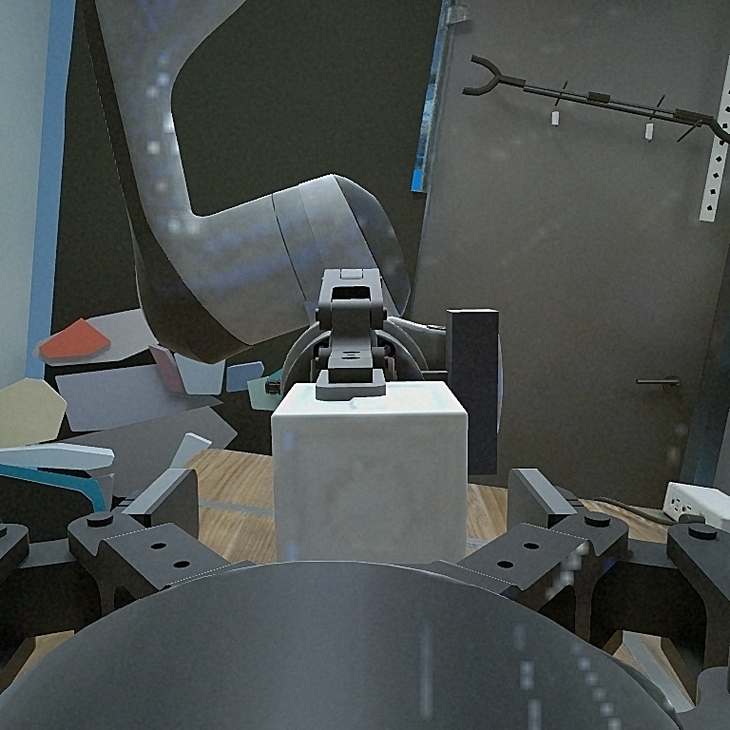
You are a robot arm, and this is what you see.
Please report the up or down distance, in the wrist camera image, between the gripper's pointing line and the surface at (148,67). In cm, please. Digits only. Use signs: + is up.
19.5
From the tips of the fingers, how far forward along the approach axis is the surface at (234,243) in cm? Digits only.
24.3
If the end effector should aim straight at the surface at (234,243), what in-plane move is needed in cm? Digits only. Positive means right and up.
(-8.1, 8.6)
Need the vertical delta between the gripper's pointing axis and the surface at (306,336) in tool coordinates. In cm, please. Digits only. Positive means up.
3.0
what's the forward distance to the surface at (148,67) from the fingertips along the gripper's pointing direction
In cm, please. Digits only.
24.4
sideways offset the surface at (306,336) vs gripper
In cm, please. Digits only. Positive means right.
-3.0
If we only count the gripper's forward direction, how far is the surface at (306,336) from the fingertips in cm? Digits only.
18.9
